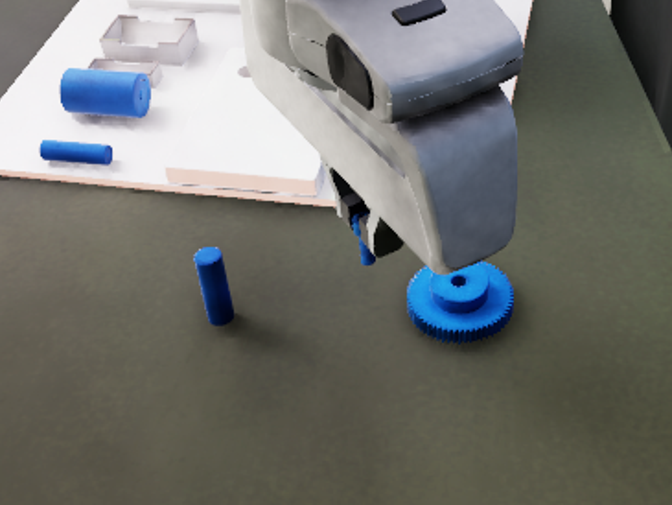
> What's the spatial distance between the thin blue rod @ (x=81, y=155) and the large blue cylinder @ (x=124, y=100)?
a: 2.6 centimetres
b: 0.6 centimetres
c: 5.5 centimetres
d: 1.3 centimetres
c
> which one closer to camera, the blue round disc @ (x=444, y=312) or the large blue cylinder @ (x=124, y=100)?
a: the blue round disc
b: the large blue cylinder
a
> Next: the spot at pixel (x=243, y=281) or the spot at pixel (x=571, y=478), which is closer to the camera?
a: the spot at pixel (x=571, y=478)
b: the spot at pixel (x=243, y=281)
a
> How far are the blue round disc @ (x=444, y=312) and the spot at pixel (x=236, y=59) from each other?
a: 8.7 centimetres
b: 30.1 centimetres
c: 16.2 centimetres
b
> Estimate the camera's range to the thin blue rod @ (x=81, y=155).
a: 37.3 centimetres
b: 73.3 centimetres
b
> how far apart the spot at pixel (x=243, y=281) and the spot at pixel (x=278, y=426)
a: 11.8 centimetres
b: 7.5 centimetres
a
> The spot at pixel (x=304, y=340) or the spot at pixel (x=236, y=59): which one is farther away from the camera?
a: the spot at pixel (x=304, y=340)
b: the spot at pixel (x=236, y=59)
b
